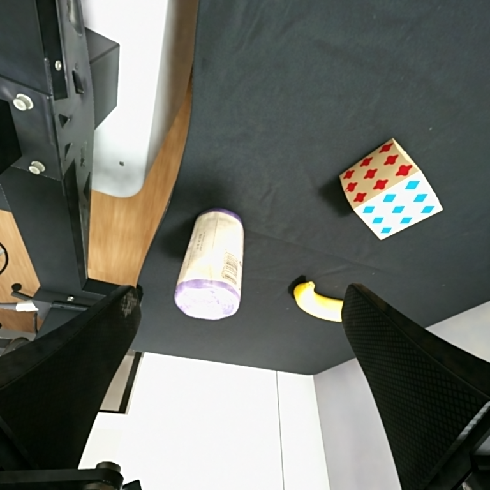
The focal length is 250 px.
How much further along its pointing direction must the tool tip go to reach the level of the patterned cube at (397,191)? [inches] Roughly 4.3 in ahead of the tips.
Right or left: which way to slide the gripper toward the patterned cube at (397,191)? From what I can see, right.
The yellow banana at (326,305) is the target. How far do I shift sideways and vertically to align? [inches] Approximately 5.6 in to the right and 8.1 in down.
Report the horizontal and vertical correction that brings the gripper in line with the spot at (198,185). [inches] Move 1.9 in to the left and 0.5 in up to align with the spot at (198,185).
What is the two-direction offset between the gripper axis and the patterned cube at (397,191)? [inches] To line the gripper up with the patterned cube at (397,191) in its own frame, it should move 5.1 in to the right and 1.0 in up.
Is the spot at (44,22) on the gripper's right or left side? Left, that's it.
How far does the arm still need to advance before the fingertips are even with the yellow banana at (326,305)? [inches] The yellow banana at (326,305) is 9.3 in ahead.
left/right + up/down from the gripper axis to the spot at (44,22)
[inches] To center the spot at (44,22) on the tool axis, the gripper moves 4.5 in to the left and 5.1 in up.
